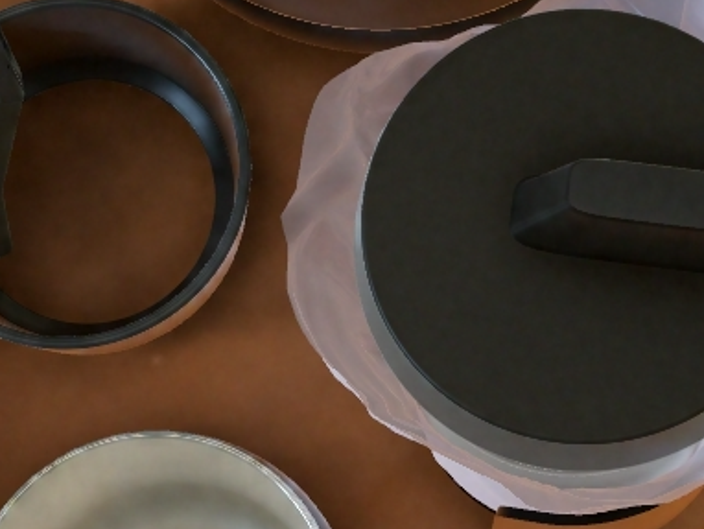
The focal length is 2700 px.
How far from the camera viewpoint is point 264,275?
0.586 meters

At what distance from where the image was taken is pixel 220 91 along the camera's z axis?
0.565 m

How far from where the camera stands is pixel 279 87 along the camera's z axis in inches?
23.42

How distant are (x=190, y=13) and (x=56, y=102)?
1.40 inches

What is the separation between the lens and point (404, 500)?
0.574 metres

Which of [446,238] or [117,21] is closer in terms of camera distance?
[446,238]

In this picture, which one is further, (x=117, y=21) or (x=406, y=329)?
(x=117, y=21)

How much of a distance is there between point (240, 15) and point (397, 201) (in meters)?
0.176

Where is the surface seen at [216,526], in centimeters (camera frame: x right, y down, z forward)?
(-2.8, 5.5, 56.7)

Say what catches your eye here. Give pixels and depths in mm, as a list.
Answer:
- dark grey plastic ring (56, 48): 589 mm

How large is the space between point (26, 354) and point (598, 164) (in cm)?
21.5

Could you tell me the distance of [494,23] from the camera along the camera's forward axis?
1.908ft

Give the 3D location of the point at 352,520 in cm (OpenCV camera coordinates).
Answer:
(0.0, 5.5, 57.4)

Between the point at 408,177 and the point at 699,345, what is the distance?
0.053 metres

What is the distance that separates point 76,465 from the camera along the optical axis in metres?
0.528

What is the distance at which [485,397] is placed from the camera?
16.43 inches

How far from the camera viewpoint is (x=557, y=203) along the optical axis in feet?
1.329
